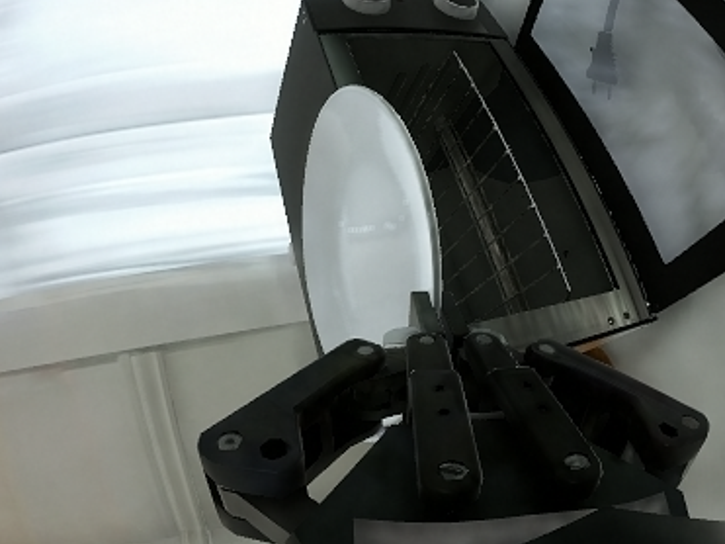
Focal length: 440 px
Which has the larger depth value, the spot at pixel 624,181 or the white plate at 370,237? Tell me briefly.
The spot at pixel 624,181, it's more distant.
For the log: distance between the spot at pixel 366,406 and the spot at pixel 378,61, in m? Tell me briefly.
It comes to 0.330m.
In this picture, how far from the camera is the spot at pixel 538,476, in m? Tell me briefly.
Roughly 0.076m from the viewpoint.
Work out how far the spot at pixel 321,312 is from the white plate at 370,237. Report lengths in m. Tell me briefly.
Estimated: 0.086m.
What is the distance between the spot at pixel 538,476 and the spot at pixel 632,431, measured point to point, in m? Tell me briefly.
The distance is about 0.038m.
